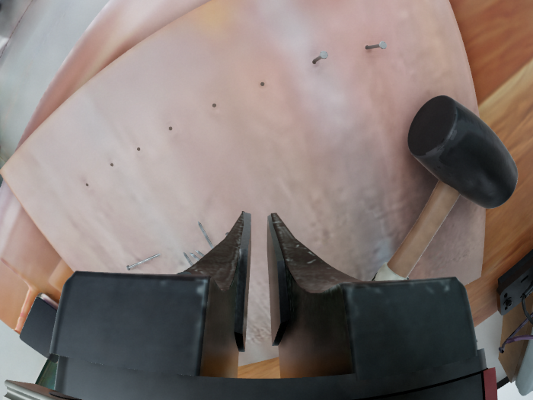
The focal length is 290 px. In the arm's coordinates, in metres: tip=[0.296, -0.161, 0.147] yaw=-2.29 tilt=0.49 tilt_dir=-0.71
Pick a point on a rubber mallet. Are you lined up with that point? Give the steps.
Rubber mallet: pixel (482, 153)
Spot straight below the gripper: (256, 169)
Gap right in the image: about 0.134 m
Gap up in the image: about 0.039 m
Image right, in the arm's axes = (cos(yaw), sin(yaw)) = (cos(-2.29), sin(-2.29)) = (-0.659, -0.752)
Image up, in the arm's axes = (-sin(yaw), cos(yaw)) = (0.752, -0.659)
Move = gap right * image right + gap up * image up = 0.134 * (-0.659, -0.752) + 0.039 * (0.752, -0.659) = (-0.059, -0.126) m
Target = tip + move = (0.296, -0.161) + (-0.059, -0.126) = (0.237, -0.287) m
Distance to move = sqrt((-0.059)^2 + (-0.126)^2) = 0.139 m
Lined up (within 0.02 m)? 0.139 >= 0.02, so no
